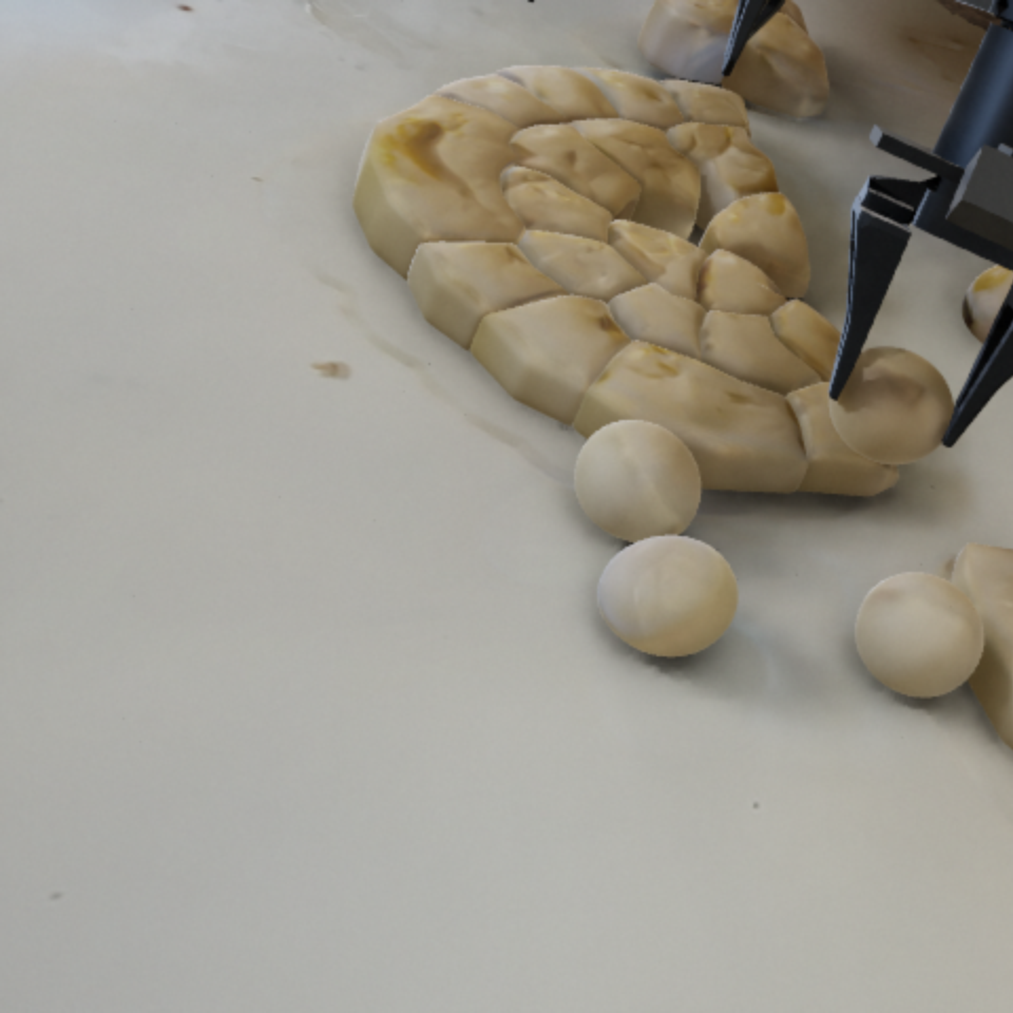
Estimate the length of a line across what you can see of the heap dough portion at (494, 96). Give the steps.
Physical size ≈ 5.3 cm
Opposite edges: (455, 81), (565, 124)
Apparent size = √((565 - 455)² + (124 - 81)²) = 118 px
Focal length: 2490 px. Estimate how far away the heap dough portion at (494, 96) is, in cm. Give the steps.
Depth = focal length · physical size / apparent size = 2490 · 5.3 / 118 = 111.8 cm
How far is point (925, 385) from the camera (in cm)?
97.1
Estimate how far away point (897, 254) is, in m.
0.93
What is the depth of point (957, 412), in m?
0.97
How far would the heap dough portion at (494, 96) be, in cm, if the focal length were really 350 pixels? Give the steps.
Depth = focal length · physical size / apparent size = 350 · 5.3 / 118 = 15.7 cm
